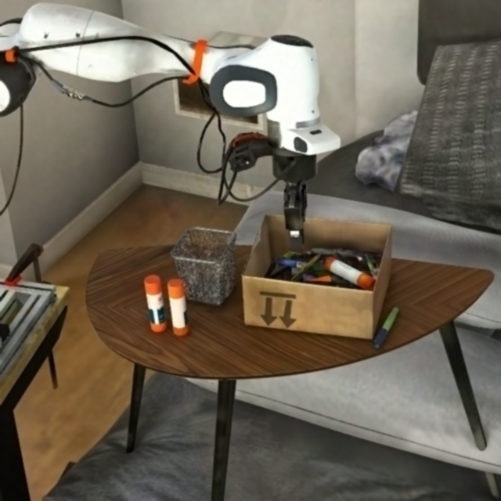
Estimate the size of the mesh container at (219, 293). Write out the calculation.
Physical size ≈ 13.7 cm
Edge pixels: (202, 302), (204, 227)
Size in the image = √((204 − 202)² + (302 − 227)²) = 75 px
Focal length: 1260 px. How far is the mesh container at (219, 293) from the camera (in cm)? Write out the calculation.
Depth = focal length × physical size / size in the image = 1260 × 13.7 / 75 = 230.2 cm
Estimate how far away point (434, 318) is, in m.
2.187
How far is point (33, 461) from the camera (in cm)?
336.6
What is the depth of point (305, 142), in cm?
202.1
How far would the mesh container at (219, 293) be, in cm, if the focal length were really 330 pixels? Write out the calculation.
Depth = focal length × physical size / size in the image = 330 × 13.7 / 75 = 60.3 cm
